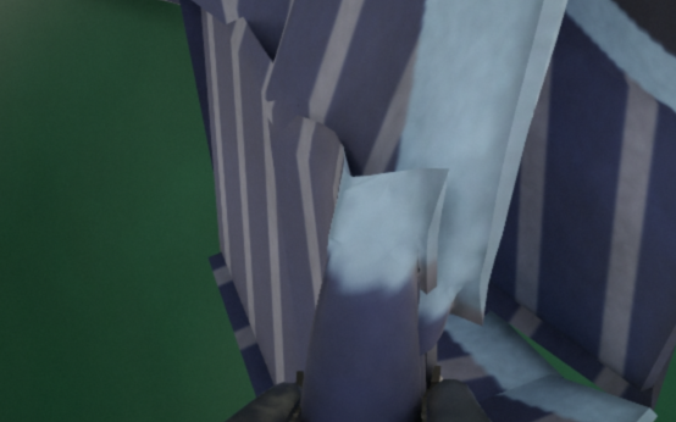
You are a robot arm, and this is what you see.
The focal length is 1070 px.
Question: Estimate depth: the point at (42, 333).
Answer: 399 mm

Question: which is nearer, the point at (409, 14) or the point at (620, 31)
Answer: the point at (409, 14)

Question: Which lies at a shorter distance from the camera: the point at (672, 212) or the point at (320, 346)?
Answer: the point at (320, 346)

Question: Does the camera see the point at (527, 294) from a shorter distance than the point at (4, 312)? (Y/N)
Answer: Y

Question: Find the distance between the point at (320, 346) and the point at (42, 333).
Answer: 304 mm

